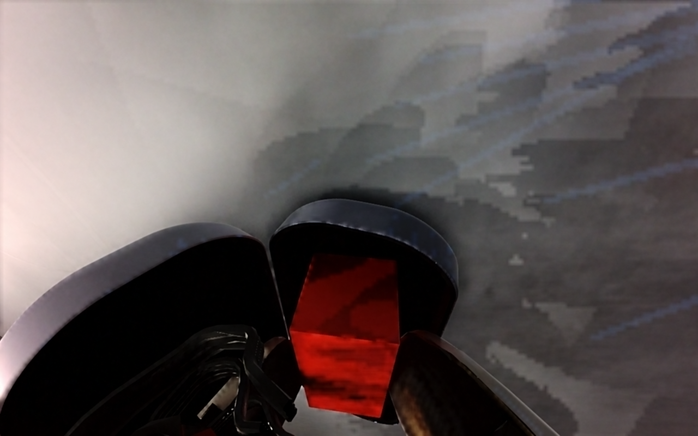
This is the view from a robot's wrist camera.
The red rectangular block at (350, 292) has a depth from the camera of 76 mm.
Pixel (109, 229) and the red rectangular block at (350, 292) are 128 mm apart.
In the real scene, pixel (99, 186) and pixel (264, 255) are separated by 81 mm, point to point.
